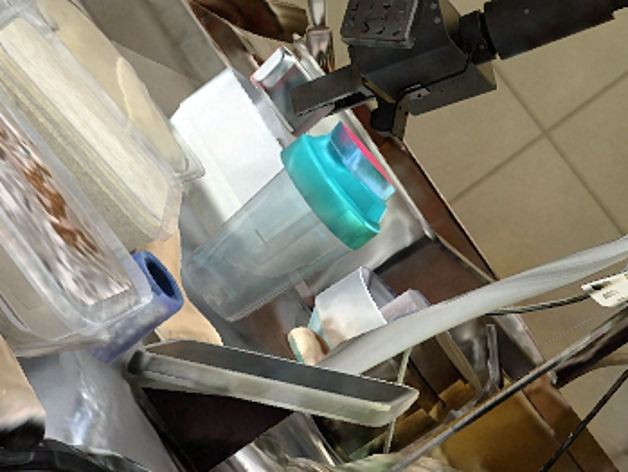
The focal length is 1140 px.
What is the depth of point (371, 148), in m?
1.050
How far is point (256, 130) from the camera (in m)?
0.969
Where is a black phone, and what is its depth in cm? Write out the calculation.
Position in the image: (369, 406)
Edge pixels: (135, 350), (406, 410)
Size in pixels = sqrt((406 - 135)**2 + (410 - 350)**2) = 278 px
Real size ~ 15.5 cm
Depth = focal length * real size / size in pixels = 1140 * 15.5 / 278 = 63.6 cm
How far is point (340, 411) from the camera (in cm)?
60.0
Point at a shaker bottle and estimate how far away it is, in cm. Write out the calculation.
Position in the image: (333, 179)
Edge pixels: (201, 295), (374, 157)
Size in pixels = sqrt((374 - 201)**2 + (295 - 157)**2) = 221 px
Real size ~ 16.3 cm
Depth = focal length * real size / size in pixels = 1140 * 16.3 / 221 = 84.1 cm
